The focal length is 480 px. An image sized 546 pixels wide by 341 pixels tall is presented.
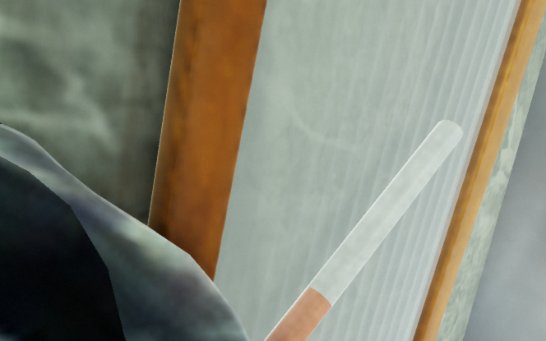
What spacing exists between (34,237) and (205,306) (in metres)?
0.03

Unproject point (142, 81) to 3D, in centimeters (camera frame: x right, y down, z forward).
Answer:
(-3.2, -2.2, 11.5)

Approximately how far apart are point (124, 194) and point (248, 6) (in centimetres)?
5.7

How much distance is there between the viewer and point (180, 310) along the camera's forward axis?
7.7 cm

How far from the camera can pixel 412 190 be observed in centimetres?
17.0

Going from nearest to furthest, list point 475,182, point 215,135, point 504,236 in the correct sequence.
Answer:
point 215,135 < point 475,182 < point 504,236

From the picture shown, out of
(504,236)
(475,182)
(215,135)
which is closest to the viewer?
(215,135)

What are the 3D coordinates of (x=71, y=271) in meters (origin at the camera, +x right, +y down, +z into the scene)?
(-0.027, 0.014, 0.063)

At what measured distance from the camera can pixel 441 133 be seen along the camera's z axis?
0.589 ft

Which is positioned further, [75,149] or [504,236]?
[504,236]

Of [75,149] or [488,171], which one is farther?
[488,171]

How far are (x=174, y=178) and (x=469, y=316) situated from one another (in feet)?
1.15

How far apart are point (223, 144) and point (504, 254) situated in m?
0.31

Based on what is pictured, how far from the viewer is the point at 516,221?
0.34 m

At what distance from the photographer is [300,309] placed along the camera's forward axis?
15.1 centimetres

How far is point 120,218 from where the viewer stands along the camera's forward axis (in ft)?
0.27

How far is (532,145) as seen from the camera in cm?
32.6

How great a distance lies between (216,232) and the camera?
116mm

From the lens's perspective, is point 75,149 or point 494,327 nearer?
point 75,149

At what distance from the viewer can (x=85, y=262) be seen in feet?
0.21

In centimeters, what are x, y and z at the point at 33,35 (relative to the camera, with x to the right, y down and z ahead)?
(-4.9, -2.8, 9.4)
